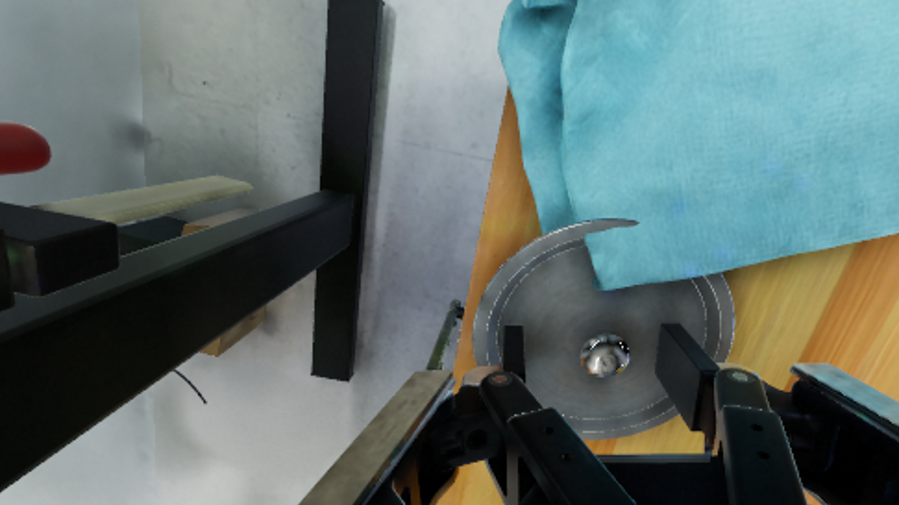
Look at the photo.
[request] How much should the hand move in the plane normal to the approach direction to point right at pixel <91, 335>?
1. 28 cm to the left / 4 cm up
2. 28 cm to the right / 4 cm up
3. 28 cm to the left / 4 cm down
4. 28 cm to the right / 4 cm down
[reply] 3
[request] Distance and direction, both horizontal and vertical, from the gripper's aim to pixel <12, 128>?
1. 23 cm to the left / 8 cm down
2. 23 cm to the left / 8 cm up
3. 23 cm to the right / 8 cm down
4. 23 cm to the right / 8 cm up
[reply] 2
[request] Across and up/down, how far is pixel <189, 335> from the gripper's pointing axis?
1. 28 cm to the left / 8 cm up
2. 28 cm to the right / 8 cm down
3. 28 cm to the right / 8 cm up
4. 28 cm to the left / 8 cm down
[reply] 4
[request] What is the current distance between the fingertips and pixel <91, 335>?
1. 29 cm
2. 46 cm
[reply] 1
